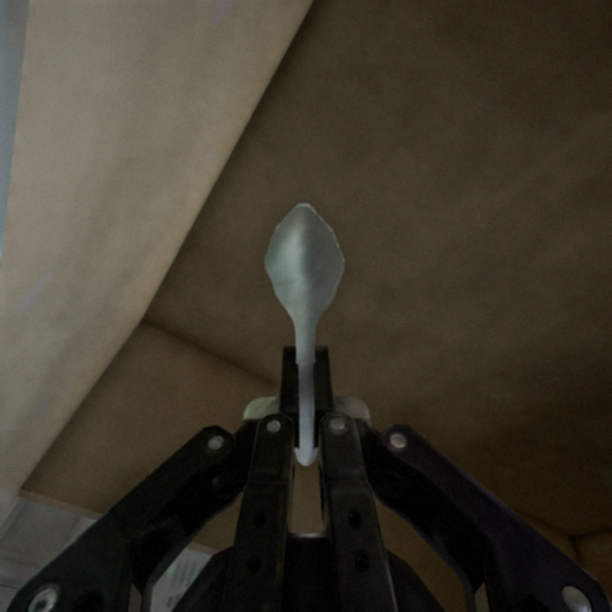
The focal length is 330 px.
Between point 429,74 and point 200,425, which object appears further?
point 200,425

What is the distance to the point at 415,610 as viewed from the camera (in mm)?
71

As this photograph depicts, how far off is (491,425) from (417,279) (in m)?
0.14

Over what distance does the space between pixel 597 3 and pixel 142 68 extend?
137 millimetres

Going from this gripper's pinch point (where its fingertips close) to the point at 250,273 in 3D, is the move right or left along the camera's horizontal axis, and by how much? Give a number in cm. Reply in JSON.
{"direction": "left", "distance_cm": 2.9}

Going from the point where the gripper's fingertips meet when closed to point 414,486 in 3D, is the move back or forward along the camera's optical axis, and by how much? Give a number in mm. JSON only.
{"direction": "back", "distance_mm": 42}

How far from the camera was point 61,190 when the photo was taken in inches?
1.17

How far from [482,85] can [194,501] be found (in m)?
0.17

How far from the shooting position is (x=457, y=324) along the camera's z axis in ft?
0.58

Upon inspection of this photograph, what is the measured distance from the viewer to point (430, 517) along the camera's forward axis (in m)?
0.10

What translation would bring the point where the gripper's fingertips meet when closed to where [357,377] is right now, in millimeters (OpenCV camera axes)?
(33, 20, 62)

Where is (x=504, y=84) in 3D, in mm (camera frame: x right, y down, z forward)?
(66, -74, 112)

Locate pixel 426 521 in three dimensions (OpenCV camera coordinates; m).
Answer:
(0.037, 0.067, 0.103)

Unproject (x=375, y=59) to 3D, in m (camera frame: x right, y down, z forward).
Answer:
(0.023, -0.082, 0.111)

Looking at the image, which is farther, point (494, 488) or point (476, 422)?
point (494, 488)

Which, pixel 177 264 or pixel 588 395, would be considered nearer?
pixel 177 264

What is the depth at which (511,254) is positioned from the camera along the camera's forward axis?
150 millimetres

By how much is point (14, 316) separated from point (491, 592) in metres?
0.10

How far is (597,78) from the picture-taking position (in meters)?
0.11

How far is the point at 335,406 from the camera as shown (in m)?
0.12

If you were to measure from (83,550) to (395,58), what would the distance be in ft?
0.54

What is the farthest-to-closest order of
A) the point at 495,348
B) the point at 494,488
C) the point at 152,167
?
the point at 494,488 > the point at 495,348 > the point at 152,167

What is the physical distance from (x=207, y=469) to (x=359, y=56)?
0.453 feet

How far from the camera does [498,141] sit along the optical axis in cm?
12.2

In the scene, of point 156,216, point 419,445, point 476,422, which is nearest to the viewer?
point 156,216

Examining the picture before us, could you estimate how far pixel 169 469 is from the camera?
0.10 m

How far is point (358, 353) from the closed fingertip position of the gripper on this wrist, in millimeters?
57
